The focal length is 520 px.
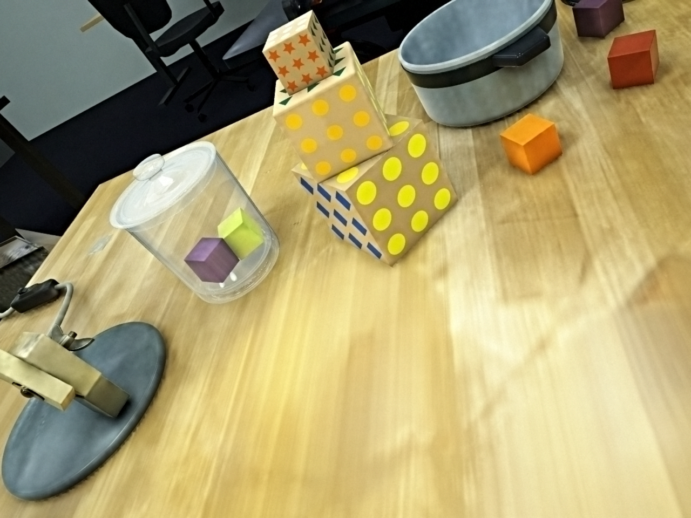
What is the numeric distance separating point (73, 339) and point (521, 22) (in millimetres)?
436

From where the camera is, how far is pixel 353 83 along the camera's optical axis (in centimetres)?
29.2

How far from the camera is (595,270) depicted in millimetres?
276

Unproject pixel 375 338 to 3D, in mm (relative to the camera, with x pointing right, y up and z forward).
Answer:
(18, -48, 316)

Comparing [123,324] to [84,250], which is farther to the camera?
[84,250]

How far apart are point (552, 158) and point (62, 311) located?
451 millimetres

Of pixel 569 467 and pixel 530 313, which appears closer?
pixel 569 467

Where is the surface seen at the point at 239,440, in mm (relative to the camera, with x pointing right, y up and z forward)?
(-63, -108, 311)

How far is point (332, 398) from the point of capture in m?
0.300

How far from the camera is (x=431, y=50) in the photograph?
47.7cm

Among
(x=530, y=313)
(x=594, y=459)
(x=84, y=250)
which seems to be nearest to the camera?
(x=594, y=459)

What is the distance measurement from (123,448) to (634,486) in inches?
12.05

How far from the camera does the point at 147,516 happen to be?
0.305 m

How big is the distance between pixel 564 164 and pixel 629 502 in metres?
0.215

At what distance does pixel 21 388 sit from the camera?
329 millimetres

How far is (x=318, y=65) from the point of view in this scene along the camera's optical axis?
0.967 feet

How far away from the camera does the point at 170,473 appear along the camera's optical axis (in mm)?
319
